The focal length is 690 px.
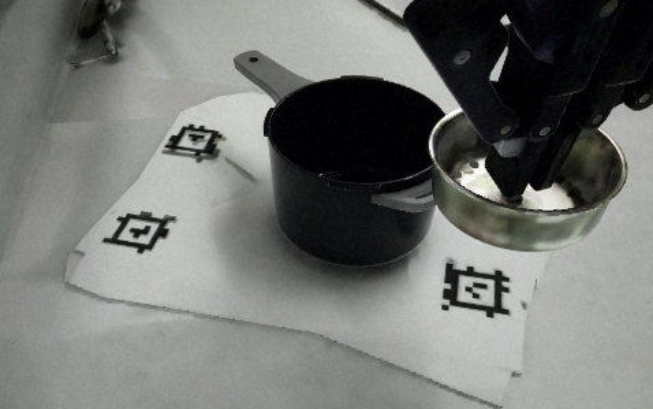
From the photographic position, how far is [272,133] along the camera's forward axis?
17.31 inches

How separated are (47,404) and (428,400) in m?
0.206

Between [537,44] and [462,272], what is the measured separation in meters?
0.236

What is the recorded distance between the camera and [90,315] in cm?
41.2

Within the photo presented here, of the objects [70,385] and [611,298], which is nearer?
[70,385]

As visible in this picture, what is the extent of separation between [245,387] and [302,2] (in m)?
0.478

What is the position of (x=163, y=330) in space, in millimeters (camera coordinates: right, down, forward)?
(-97, 75, 405)

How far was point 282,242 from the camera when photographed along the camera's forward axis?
460 mm

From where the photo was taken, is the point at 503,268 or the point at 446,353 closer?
the point at 446,353

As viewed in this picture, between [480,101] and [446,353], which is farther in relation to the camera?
[446,353]

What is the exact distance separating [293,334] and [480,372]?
0.351 ft

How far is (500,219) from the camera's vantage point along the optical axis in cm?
27.3

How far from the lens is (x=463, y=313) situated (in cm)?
41.8

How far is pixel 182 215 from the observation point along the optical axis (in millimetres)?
477

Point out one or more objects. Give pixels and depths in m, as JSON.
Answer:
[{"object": "black pot", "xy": [366, 188], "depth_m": 0.384}]

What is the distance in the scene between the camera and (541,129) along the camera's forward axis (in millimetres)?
257

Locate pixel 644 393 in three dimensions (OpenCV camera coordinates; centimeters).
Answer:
(17.0, 10.1, 38.2)

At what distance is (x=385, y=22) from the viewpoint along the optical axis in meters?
0.702
